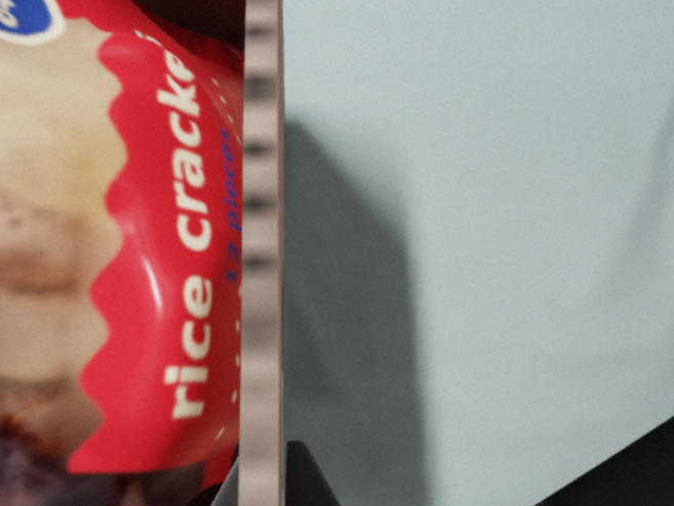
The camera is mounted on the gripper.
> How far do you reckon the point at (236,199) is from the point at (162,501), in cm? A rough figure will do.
Just about 8 centimetres.
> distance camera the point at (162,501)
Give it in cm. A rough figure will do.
16 centimetres, roughly.
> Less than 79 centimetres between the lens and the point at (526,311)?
Yes
